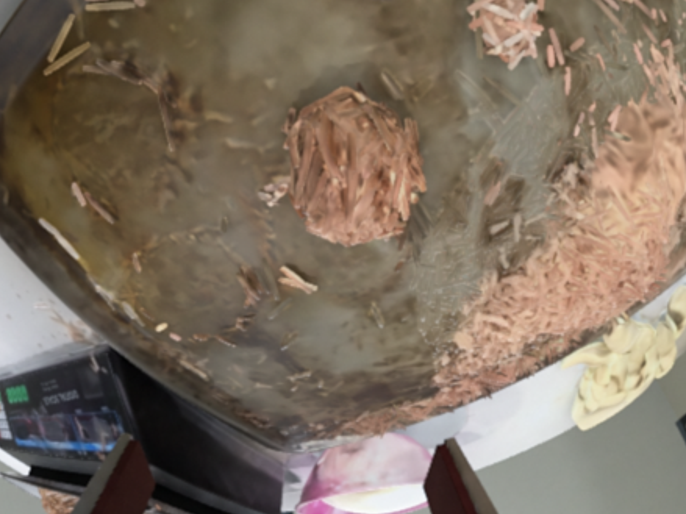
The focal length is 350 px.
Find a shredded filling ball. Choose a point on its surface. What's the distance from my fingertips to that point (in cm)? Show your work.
Where the fingertips would meet: at (286, 476), depth ~ 9.0 cm
Shredded filling ball: at (369, 174), depth ~ 13.9 cm
Ahead = object depth - fingertip depth = 13.9 - 9.0 = 4.9 cm
Right of the fingertips ~ 3.2 cm
Down from the fingertips ~ -9.9 cm
Straight-line distance = sqrt(ahead**2 + right**2 + down**2) = sqrt(4.9**2 + 3.2**2 + (-9.9)**2) = 11.5 cm
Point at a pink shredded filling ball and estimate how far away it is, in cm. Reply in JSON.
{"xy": [499, 21], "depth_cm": 11.7}
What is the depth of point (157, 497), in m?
0.24
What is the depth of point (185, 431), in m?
0.27
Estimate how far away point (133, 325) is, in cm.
23.8
